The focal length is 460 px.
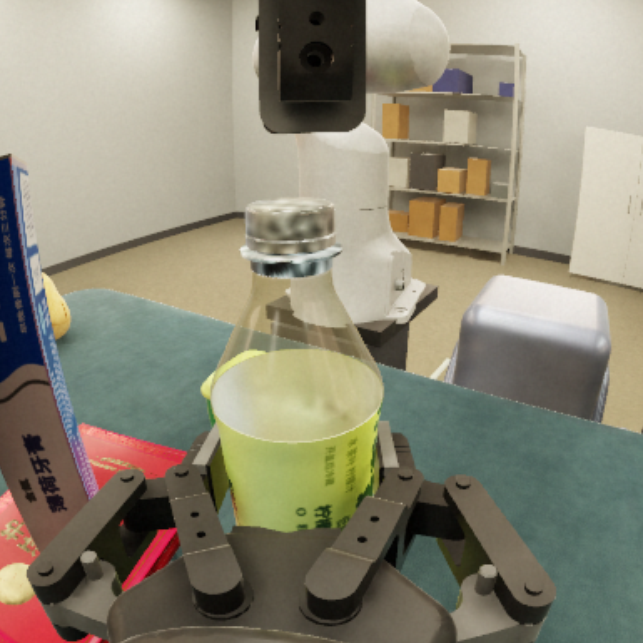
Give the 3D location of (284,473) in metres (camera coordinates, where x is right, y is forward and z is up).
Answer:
(-0.012, 0.141, -0.048)

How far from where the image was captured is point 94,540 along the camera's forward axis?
109 millimetres

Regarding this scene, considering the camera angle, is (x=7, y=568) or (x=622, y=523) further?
(x=622, y=523)

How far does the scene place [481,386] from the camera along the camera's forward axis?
595 mm

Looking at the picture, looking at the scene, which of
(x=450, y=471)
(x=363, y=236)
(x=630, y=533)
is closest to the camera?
(x=630, y=533)

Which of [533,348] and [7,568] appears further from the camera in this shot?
[533,348]

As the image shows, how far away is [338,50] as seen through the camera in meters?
0.077

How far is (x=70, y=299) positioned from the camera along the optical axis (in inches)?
27.91

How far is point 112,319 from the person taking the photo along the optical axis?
623 mm

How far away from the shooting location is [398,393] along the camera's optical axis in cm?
44.2

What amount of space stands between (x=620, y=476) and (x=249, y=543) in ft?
1.102

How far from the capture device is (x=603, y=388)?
575mm

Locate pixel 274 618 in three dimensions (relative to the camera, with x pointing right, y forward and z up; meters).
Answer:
(-0.011, 0.088, -0.066)

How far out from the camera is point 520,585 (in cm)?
9.2

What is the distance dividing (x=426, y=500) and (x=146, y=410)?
13.58 inches

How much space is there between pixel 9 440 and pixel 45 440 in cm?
2.3

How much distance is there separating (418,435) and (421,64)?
0.365 metres

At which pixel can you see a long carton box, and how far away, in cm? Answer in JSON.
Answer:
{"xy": [35, 450], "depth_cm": 22.0}
